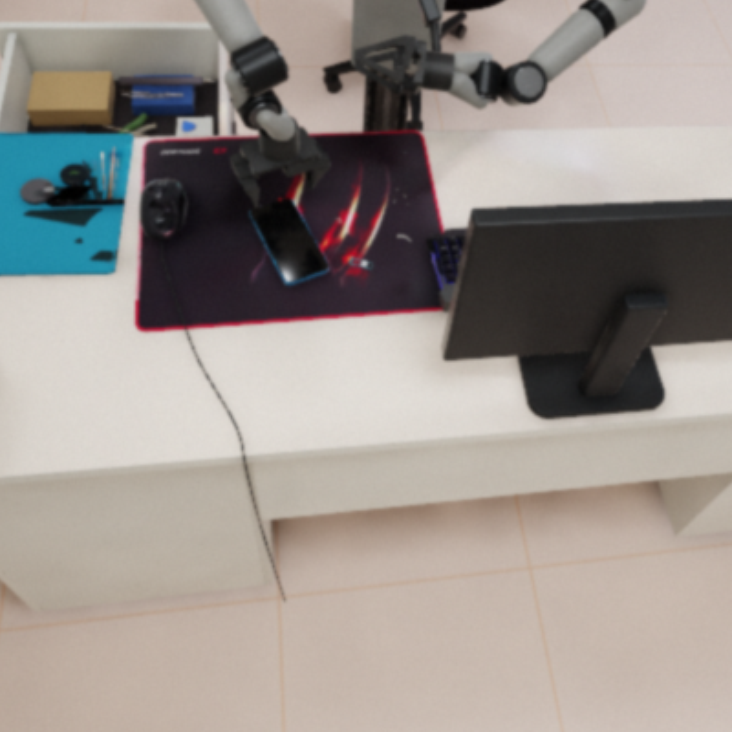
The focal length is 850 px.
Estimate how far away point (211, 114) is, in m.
1.762
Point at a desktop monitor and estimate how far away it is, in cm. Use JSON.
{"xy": [637, 268], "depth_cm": 105.5}
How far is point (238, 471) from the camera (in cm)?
130.0
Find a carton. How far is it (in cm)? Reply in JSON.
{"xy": [75, 94], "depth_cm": 168.7}
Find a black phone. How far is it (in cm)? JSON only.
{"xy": [275, 229], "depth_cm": 139.7}
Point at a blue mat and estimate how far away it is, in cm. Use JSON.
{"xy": [10, 238], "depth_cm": 133.7}
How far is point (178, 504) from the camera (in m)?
1.372
